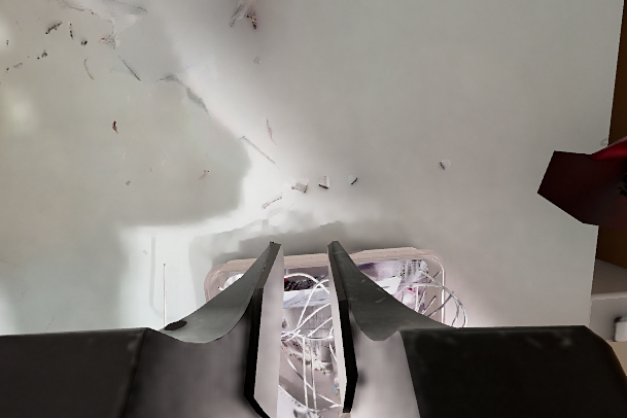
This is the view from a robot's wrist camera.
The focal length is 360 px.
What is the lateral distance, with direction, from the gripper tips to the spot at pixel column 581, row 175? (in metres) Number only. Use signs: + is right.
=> 0.17
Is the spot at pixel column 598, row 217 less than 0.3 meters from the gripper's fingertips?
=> Yes
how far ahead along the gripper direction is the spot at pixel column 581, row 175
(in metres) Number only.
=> 0.07
